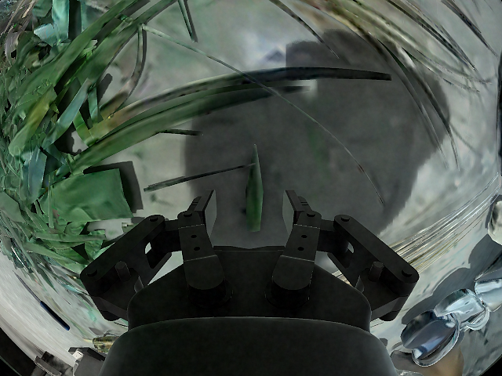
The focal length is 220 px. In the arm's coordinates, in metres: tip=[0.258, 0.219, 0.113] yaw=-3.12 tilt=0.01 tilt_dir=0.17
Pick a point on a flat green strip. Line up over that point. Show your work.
Flat green strip: at (252, 224)
Where the gripper would land: (249, 191)
Offset right in the image ≈ 0.003 m
Offset up in the image ≈ -0.031 m
Image right, in the arm's axes = (cos(yaw), sin(yaw)) = (cos(-3.12), sin(-3.12)) = (-1.000, -0.022)
Image up, in the arm's axes = (-sin(yaw), cos(yaw)) = (0.022, -1.000)
Move = offset right * image right + offset up * image up = 0.003 * (-1.000, -0.022) + (-0.031) * (0.022, -1.000) = (-0.004, 0.031) m
Goal = tip + move = (0.258, 0.219) + (-0.004, 0.031) = (0.254, 0.250) m
Length of the move = sqrt((-0.004)^2 + 0.031^2) = 0.031 m
Lined up before the move (within 0.02 m)? 0.031 >= 0.02, so no
